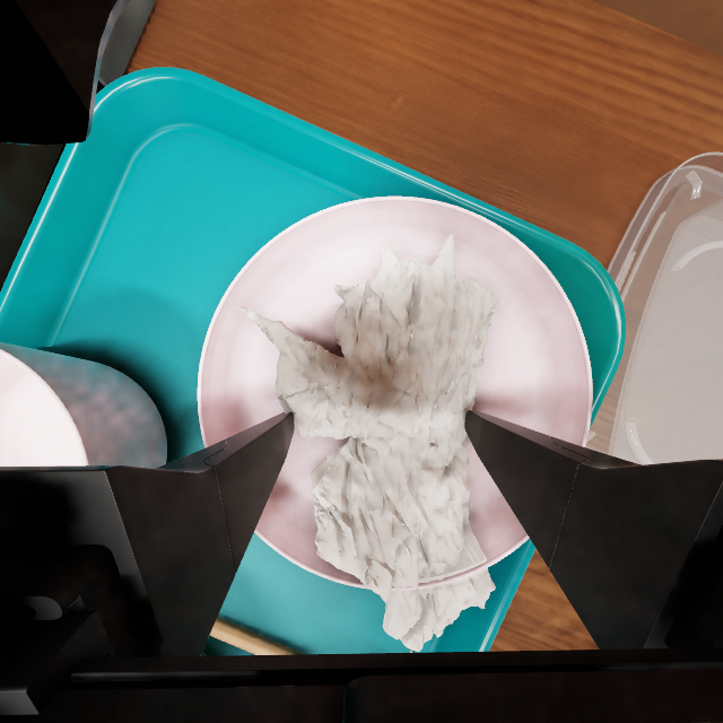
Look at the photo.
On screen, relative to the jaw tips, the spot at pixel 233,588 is lower.
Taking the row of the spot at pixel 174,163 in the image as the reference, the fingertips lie below it.
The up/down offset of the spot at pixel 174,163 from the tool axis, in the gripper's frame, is 14 cm up.
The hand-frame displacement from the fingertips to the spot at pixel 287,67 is 5 cm to the left, 19 cm up and 7 cm forward.
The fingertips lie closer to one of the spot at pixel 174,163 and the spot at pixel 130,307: the spot at pixel 130,307.
